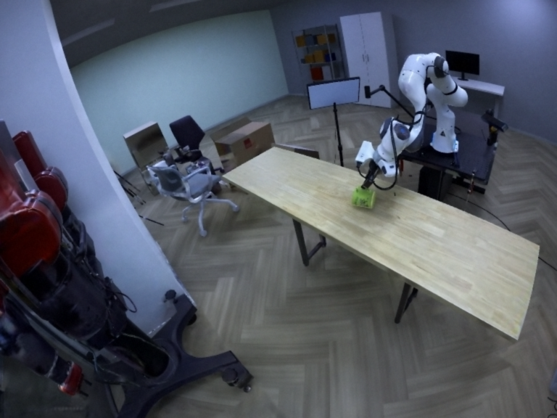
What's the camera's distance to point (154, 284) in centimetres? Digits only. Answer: 147.9
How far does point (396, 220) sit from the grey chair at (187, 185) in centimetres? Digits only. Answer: 168.9
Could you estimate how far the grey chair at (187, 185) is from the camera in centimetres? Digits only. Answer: 208.1
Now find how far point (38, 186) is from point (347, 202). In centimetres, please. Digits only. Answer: 140.3
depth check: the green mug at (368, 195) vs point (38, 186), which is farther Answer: green mug at (368, 195)
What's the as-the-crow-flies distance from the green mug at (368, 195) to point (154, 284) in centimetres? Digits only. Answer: 139.9
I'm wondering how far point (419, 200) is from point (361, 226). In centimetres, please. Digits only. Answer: 35.5
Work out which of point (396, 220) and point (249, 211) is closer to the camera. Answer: point (396, 220)
